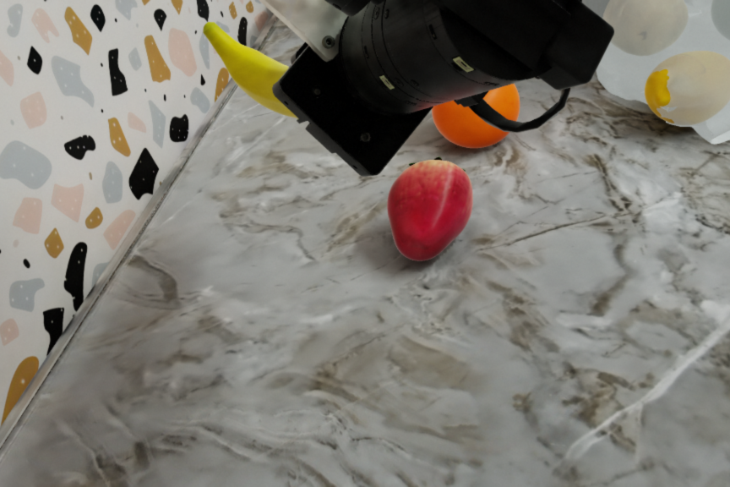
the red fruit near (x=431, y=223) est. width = 0.060m
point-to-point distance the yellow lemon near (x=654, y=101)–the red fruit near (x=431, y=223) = 0.208m
